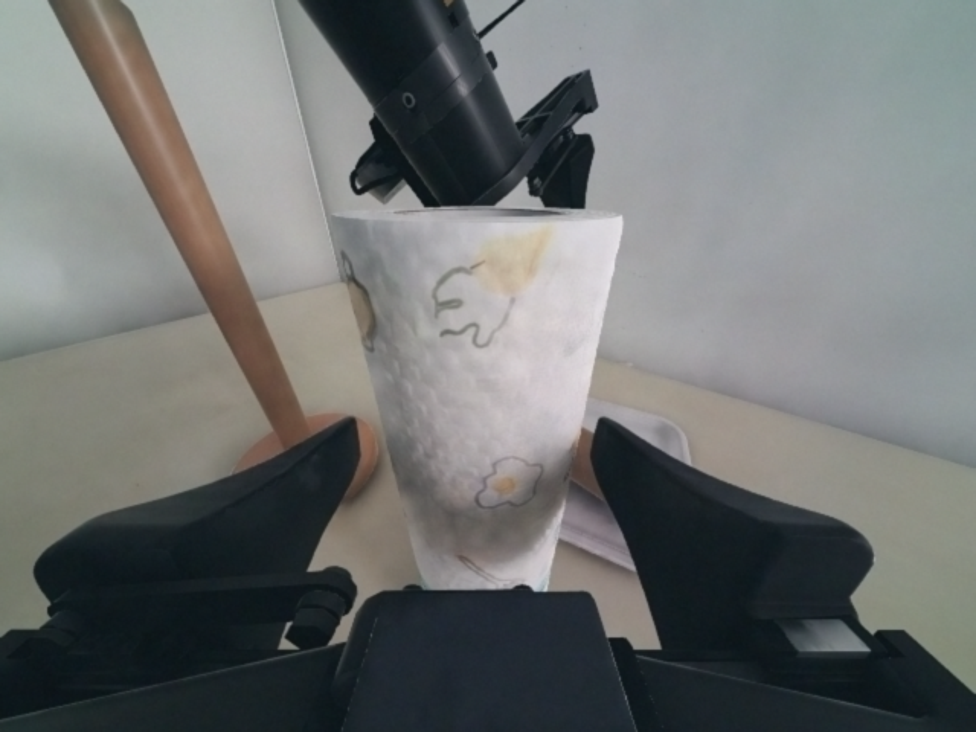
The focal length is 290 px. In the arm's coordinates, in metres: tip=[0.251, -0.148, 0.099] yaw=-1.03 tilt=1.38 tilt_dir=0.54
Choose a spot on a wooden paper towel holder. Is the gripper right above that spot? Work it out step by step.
Wooden paper towel holder: pixel (105, 37)
Where the gripper would land: (479, 596)
Gap right in the picture ≈ -0.166 m
Gap up in the picture ≈ 0.098 m
Picture right, in the arm's axes = (cos(yaw), sin(yaw)) = (cos(-1.03), sin(-1.03)) = (0.515, -0.857)
Picture up, in the arm's axes = (-sin(yaw), cos(yaw)) = (0.857, 0.515)
Move = gap right × picture right + gap up × picture up = -0.166 × (0.515, -0.857) + 0.098 × (0.857, 0.515) = (-0.002, 0.193) m
Goal = tip + move = (0.251, -0.148) + (-0.002, 0.193) = (0.249, 0.045) m
Distance to move = √((-0.002)² + 0.193²) = 0.193 m
Lined up (within 0.02 m)? 0.193 ≥ 0.02, so no
